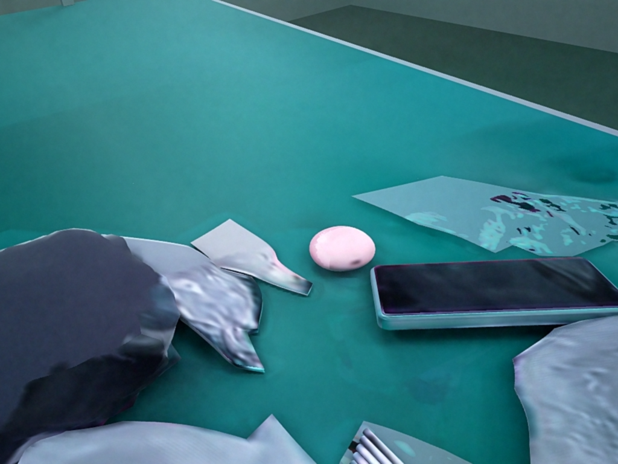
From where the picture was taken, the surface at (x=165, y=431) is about 29.1 cm away.
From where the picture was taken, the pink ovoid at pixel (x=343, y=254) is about 40.2 cm away.
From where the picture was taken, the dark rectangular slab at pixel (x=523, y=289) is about 35.8 cm away.
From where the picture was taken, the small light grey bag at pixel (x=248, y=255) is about 43.0 cm away.
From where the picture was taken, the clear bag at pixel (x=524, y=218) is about 44.4 cm away.
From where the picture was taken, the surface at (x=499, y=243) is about 42.6 cm away.
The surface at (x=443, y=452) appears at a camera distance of 28.3 cm.
